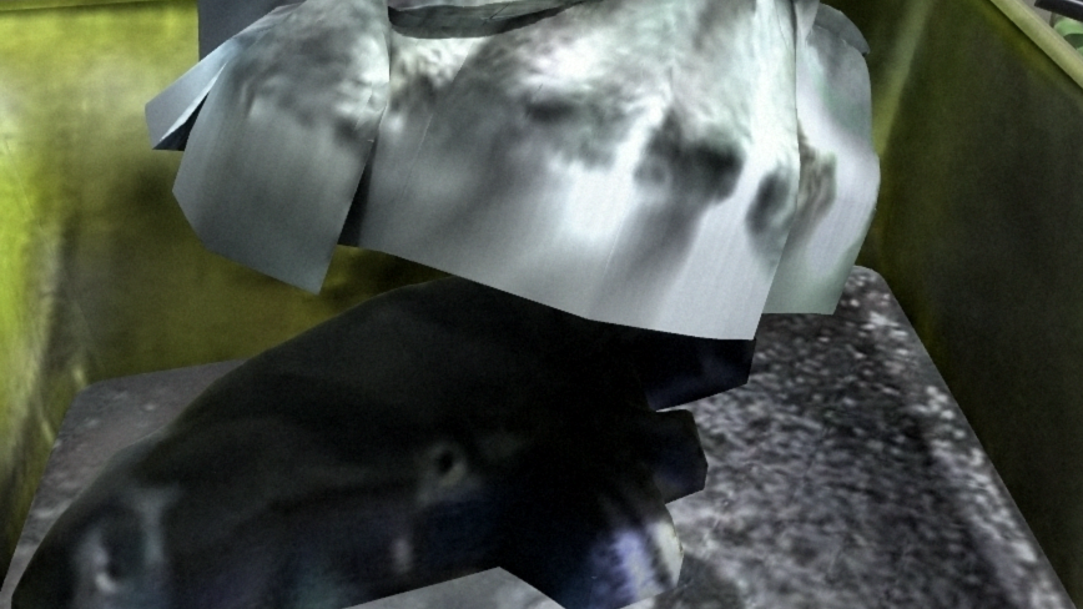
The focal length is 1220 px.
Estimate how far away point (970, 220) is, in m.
0.426
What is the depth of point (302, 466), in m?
0.349
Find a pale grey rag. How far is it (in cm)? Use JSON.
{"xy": [728, 116], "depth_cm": 28.3}
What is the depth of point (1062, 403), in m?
0.369
